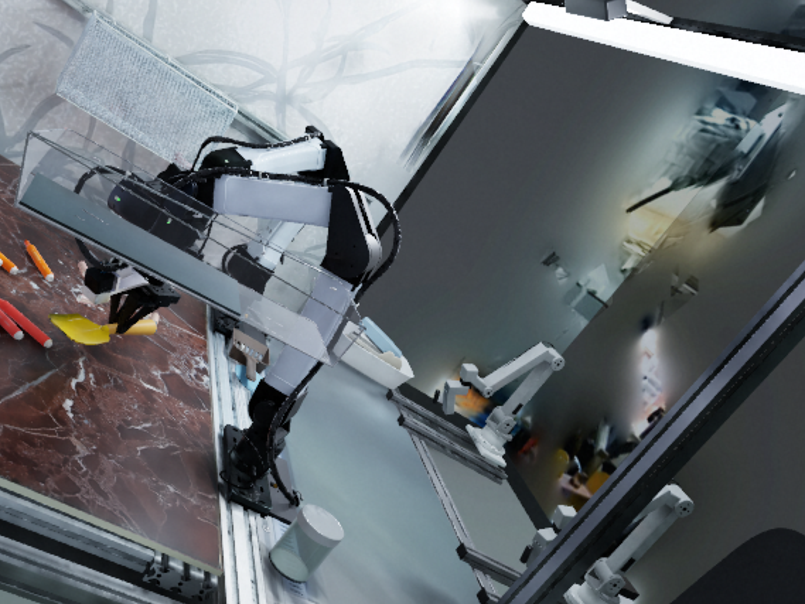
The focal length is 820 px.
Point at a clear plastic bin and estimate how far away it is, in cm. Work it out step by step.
Position in the image: (294, 314)
Edges: (22, 157), (363, 331)
Size in the image = √((363 - 22)² + (331 - 157)²) = 383 px
Actual size ≈ 35.0 cm
Distance from the camera = focal length × actual size / size in the image = 820 × 35.0 / 383 = 74.9 cm
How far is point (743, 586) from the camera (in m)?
2.231
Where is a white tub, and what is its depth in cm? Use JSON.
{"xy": [361, 359], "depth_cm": 209.4}
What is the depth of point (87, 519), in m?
0.981
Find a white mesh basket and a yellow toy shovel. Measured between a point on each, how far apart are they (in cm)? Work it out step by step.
White mesh basket: at (167, 152), depth ≈ 188.0 cm
Yellow toy shovel: at (99, 334), depth ≈ 124.5 cm
Difference in the image plane ≈ 47.5 cm
Depth difference = 188.0 - 124.5 = 63.5 cm
Total distance = √(difference in the image plane² + depth difference²) = √(47.5² + 63.5²) = 79.3 cm
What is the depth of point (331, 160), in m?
1.629
